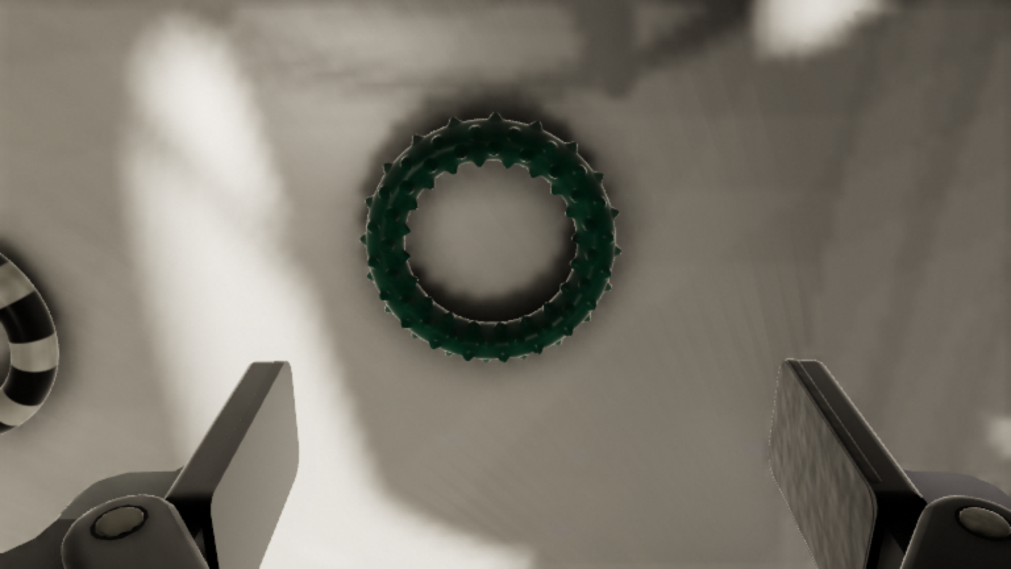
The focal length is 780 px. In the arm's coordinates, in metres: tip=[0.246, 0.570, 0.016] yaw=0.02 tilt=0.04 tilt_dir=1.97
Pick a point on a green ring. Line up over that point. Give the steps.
Green ring: pixel (435, 157)
Where the gripper would land: (529, 267)
Error right in the image ≈ -0.021 m
Error up in the image ≈ 0.029 m
Image right, in the arm's axes = (cos(yaw), sin(yaw)) = (cos(0.02), sin(0.02)) = (1.000, 0.020)
Image up, in the arm's axes = (-sin(yaw), cos(yaw)) = (-0.020, 1.000)
Move = error right · image right + error up · image up = -0.021 · (1.000, 0.020) + 0.029 · (-0.020, 1.000) = (-0.022, 0.029) m
Target = tip + move = (0.246, 0.570) + (-0.022, 0.029) = (0.224, 0.599) m
Length of the move = √((-0.022)² + 0.029²) = 0.036 m
Lined up already (within 0.02 m)? 0.036 ≥ 0.02, so no
